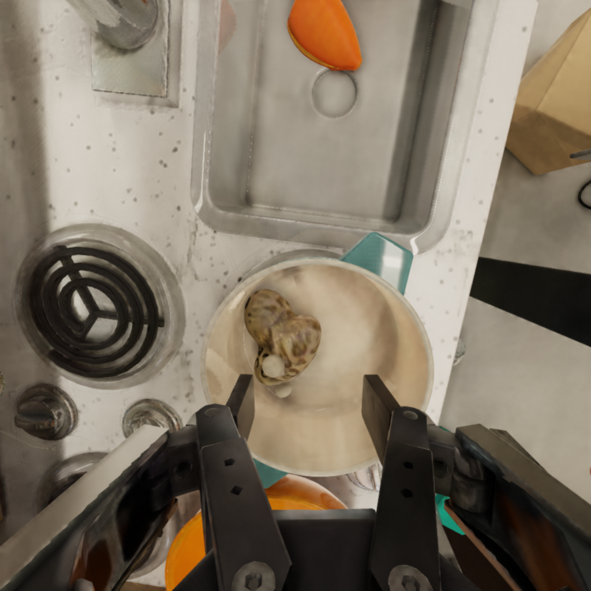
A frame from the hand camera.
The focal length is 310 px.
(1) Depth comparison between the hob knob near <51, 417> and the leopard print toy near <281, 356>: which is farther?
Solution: It would be the hob knob.
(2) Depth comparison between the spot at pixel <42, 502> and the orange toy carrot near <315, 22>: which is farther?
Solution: It would be the spot at pixel <42, 502>.
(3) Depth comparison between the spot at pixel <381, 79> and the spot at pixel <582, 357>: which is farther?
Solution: It would be the spot at pixel <582, 357>.
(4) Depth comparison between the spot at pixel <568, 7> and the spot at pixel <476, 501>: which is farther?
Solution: It would be the spot at pixel <568, 7>.
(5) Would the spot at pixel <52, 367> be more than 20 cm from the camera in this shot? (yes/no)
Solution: Yes.
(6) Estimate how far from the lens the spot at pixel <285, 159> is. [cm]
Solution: About 27.7 cm from the camera.
